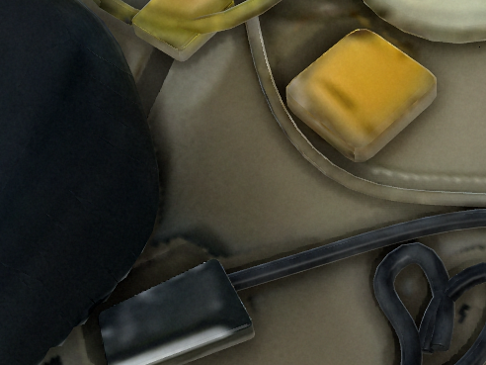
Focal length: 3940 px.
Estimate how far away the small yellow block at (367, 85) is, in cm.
168.4
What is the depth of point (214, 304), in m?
1.651
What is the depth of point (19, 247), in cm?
163.1
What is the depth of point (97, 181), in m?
1.652
